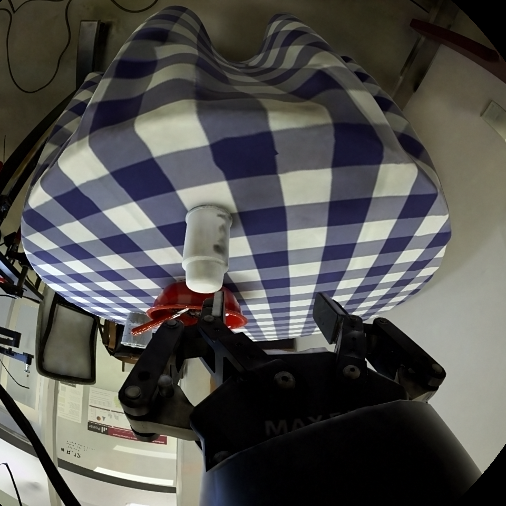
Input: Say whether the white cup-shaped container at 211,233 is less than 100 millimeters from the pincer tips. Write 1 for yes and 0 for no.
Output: 1
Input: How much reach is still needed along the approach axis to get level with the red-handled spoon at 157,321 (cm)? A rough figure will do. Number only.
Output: 17
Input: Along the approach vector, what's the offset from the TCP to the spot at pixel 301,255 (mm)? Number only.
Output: 117
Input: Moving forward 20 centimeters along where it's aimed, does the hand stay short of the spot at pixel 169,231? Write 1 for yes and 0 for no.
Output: 0
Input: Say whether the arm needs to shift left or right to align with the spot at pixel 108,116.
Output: left
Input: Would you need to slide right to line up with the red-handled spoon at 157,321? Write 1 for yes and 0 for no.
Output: 0
